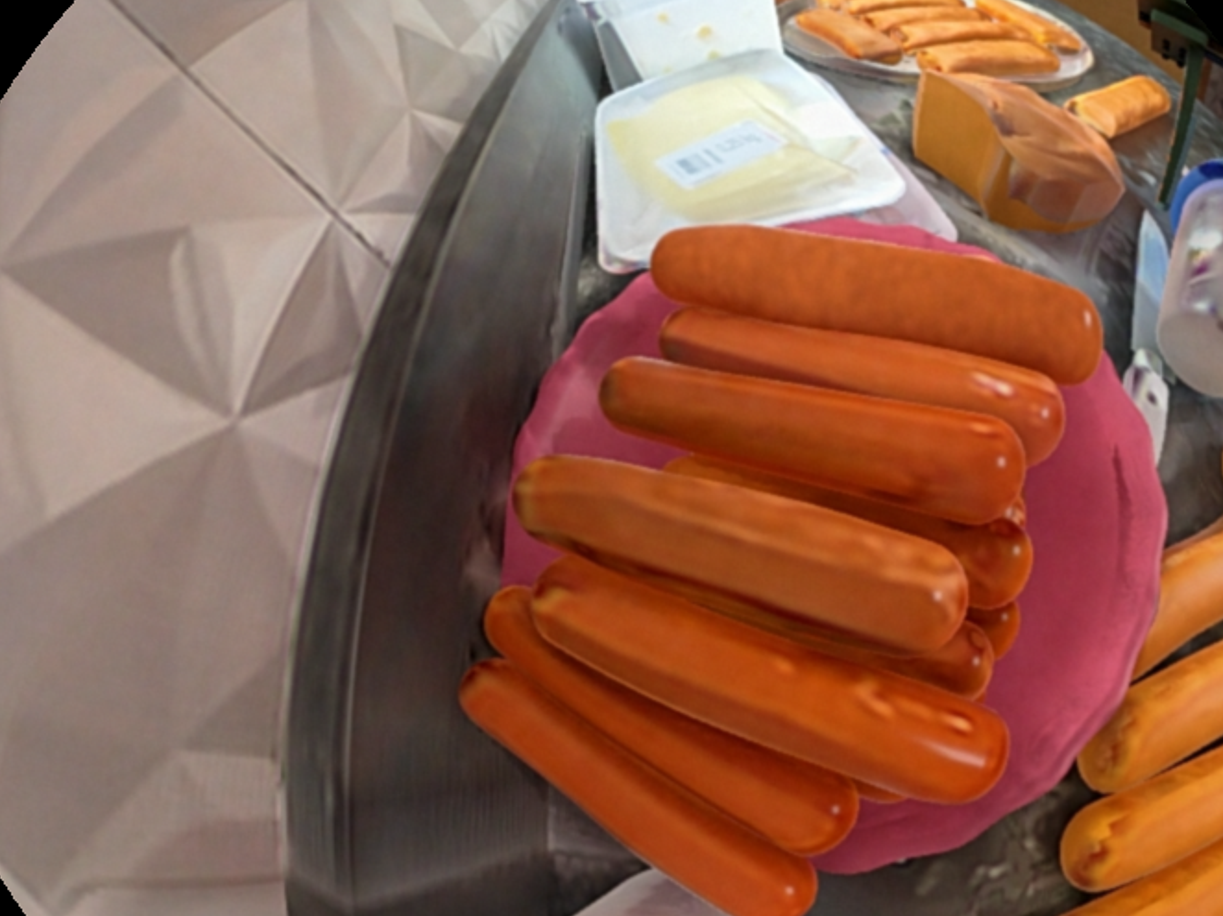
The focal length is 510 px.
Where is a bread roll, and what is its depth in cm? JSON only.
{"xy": [1153, 717], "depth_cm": 7.9}
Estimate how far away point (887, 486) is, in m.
0.100
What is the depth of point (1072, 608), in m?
0.108
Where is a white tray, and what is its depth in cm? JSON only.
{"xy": [701, 148], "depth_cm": 22.2}
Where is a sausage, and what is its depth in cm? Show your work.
Location: (680, 551)
Edges: (721, 609), (756, 491)
Size in the image = sqrt((756 - 721)^2 + (609 - 491)^2) = 123 px
True size ≈ 2.7 cm
Distance = focal length * true size / size in the image = 510 * 2.7 / 123 = 11.2 cm
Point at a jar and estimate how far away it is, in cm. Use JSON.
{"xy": [1185, 338], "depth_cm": 10.5}
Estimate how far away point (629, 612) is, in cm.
10.9
